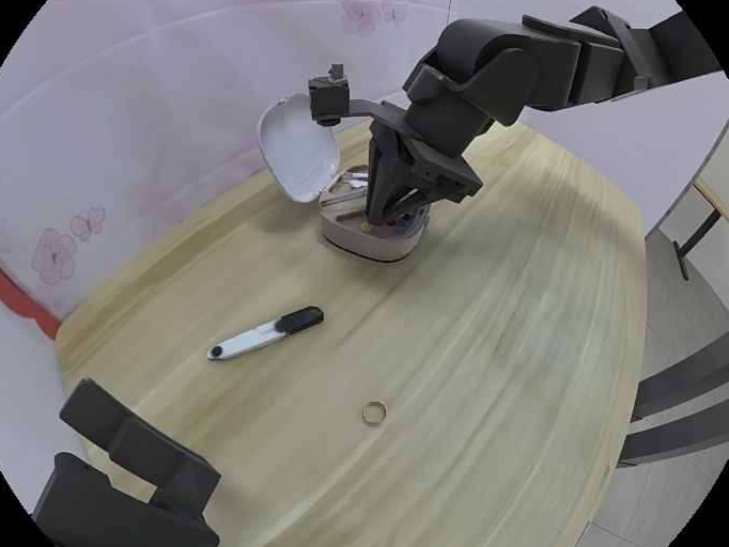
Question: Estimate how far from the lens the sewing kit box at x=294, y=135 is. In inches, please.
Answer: 11.2 in

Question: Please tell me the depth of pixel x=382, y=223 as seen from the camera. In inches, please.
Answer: 10.7 in

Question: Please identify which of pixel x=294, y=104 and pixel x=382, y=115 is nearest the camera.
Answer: pixel x=382, y=115

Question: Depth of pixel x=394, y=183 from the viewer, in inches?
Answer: 8.3 in

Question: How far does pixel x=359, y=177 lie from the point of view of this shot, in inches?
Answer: 12.9 in

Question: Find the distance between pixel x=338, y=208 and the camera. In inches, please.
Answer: 11.9 in

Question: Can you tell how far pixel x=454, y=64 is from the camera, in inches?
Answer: 6.1 in

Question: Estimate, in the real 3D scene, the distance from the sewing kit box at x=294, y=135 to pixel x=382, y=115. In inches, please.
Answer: 5.9 in

